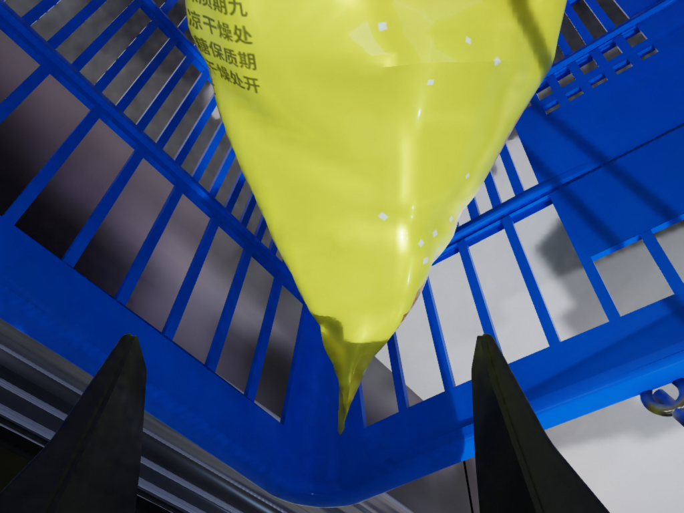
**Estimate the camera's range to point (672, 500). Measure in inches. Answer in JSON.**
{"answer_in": 24.0}

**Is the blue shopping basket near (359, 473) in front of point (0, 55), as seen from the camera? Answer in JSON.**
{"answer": true}

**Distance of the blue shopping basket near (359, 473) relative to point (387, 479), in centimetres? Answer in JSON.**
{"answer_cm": 1.1}

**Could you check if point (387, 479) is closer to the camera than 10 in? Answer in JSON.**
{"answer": true}

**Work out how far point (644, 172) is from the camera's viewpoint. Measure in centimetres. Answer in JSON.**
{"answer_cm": 20.5}

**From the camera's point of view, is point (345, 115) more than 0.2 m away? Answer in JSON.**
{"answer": false}

